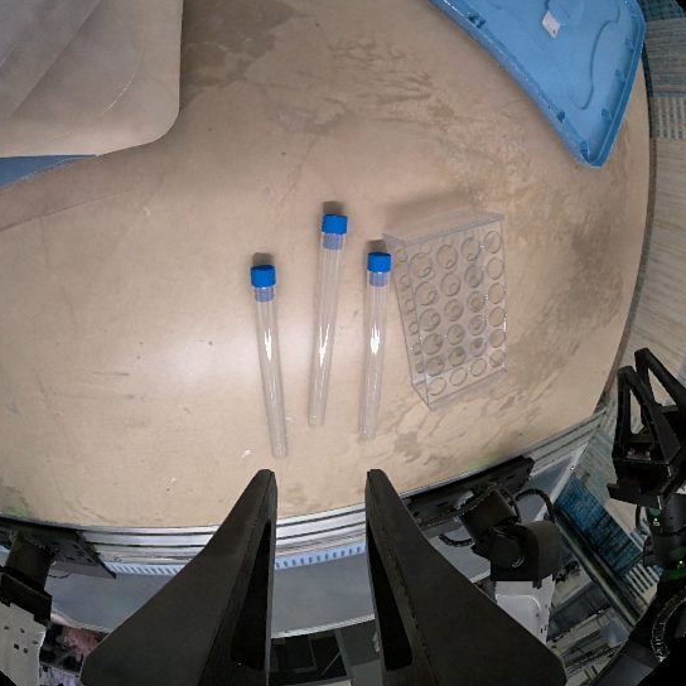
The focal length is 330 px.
In terms of depth, which comes first from the camera: the clear test tube rack near (426, 251) or the surface at (539, 328)? The clear test tube rack near (426, 251) is in front.
distance camera the surface at (13, 197) 12.2 centimetres, roughly.
Report the depth value at the blue bin lid near (530, 37). About 14.9 centimetres from the camera.
Which of these two is further from the camera: the surface at (155, 285), the surface at (617, 280)? That's the surface at (617, 280).
For the log: distance between the clear test tube rack near (426, 251) and the surface at (397, 155)? I'd say 6.8 centimetres.
Of the surface at (383, 372) and the surface at (397, 155), which has the smaller depth? Pretty sure it's the surface at (397, 155).
